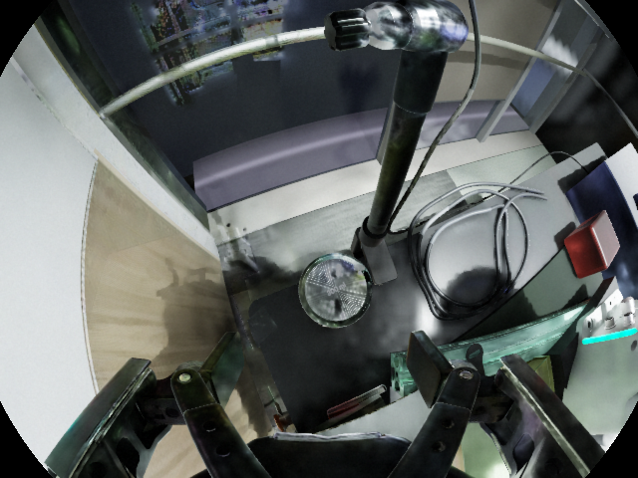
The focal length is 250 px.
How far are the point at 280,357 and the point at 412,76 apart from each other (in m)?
0.26

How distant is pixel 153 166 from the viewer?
2.527 ft

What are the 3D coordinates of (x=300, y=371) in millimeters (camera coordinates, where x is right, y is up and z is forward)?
(-19, -138, 231)

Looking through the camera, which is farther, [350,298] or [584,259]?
[584,259]

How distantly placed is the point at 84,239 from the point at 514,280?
28.70 inches

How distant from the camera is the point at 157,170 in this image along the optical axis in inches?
31.52

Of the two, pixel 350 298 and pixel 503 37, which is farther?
pixel 503 37

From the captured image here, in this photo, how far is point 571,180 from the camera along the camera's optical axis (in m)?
0.31

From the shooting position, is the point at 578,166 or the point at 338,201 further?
the point at 338,201

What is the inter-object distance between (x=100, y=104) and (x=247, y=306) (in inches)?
41.90

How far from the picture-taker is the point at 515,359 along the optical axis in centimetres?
6.3

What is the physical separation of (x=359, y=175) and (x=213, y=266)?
0.96m

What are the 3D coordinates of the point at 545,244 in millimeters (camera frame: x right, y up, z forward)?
(354, -9, 270)

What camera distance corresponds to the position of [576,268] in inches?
9.26

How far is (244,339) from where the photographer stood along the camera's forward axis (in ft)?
3.61

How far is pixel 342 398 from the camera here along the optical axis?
0.22 meters

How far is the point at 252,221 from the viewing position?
1.32 m
